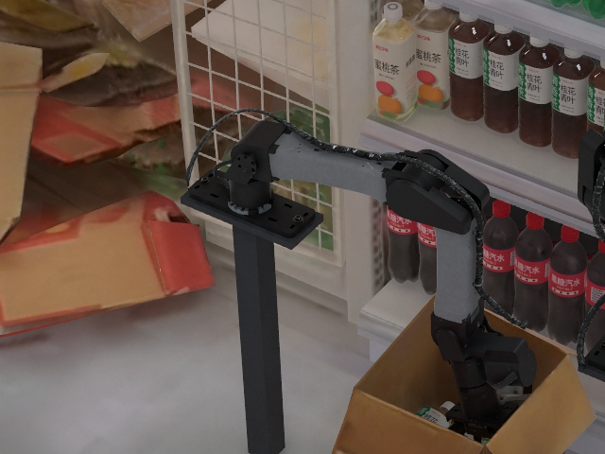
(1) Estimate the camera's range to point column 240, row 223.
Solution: 3.40m
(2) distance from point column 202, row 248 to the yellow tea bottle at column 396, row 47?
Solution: 0.72m
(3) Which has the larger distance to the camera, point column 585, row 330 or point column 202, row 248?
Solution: point column 202, row 248
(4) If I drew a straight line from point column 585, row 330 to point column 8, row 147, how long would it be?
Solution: 1.46m
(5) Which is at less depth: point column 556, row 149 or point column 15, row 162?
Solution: point column 556, row 149
